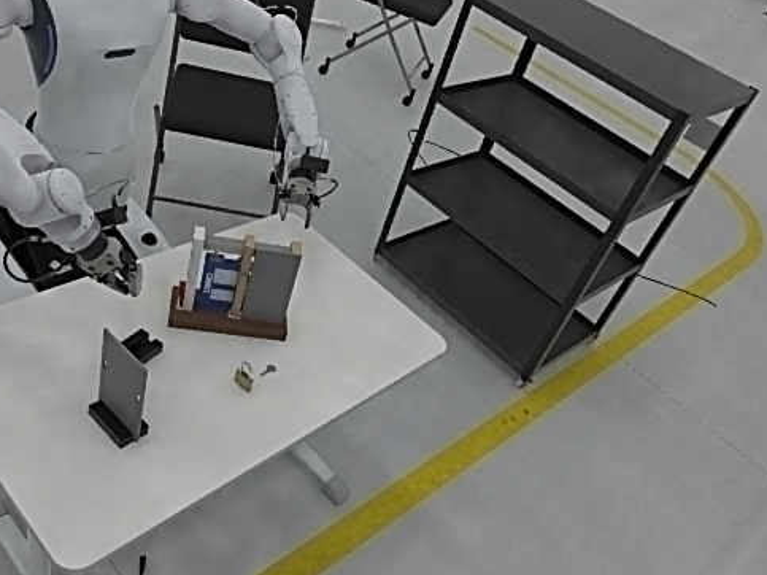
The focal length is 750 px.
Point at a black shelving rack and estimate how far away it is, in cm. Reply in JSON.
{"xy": [470, 258], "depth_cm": 310.5}
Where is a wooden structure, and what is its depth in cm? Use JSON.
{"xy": [272, 316], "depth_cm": 164.0}
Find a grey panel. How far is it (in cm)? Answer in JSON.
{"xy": [124, 370], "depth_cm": 128.7}
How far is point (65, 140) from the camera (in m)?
1.724
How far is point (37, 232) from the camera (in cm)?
216.4
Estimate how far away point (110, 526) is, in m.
1.233
